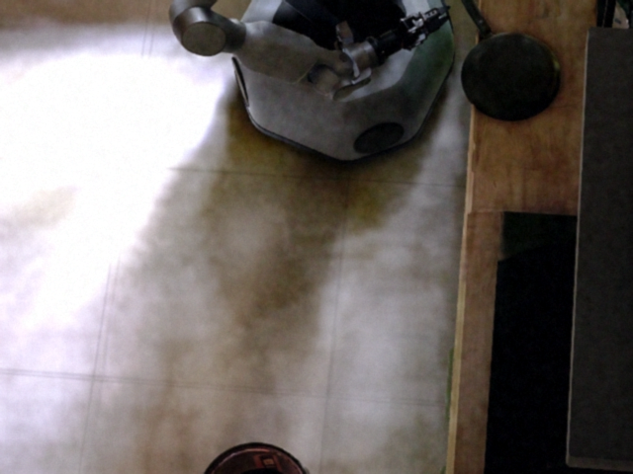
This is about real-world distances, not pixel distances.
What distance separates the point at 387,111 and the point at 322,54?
2.148ft

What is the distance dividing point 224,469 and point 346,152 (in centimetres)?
92.0

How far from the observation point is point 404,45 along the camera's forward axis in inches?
153.03

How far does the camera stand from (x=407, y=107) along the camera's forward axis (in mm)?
4436

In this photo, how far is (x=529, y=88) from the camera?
377.6 cm

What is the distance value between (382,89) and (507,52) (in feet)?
2.058

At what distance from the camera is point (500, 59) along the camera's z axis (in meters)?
3.804

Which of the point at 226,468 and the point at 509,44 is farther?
the point at 226,468

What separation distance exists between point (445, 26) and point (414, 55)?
0.468 ft

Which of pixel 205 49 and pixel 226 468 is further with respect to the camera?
pixel 226 468

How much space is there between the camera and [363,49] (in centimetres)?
382.8

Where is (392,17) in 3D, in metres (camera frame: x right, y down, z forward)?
(0.189, -0.551, 4.367)

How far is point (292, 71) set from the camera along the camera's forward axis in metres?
3.769

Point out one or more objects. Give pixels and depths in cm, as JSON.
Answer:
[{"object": "black frying pan", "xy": [505, 76], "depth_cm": 378.8}]

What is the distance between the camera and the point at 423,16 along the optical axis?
3.839 m

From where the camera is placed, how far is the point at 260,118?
4.562 m

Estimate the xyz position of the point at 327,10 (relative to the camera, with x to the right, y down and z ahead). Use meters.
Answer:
(0.028, -0.558, 4.294)

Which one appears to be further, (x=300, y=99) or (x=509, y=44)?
(x=300, y=99)
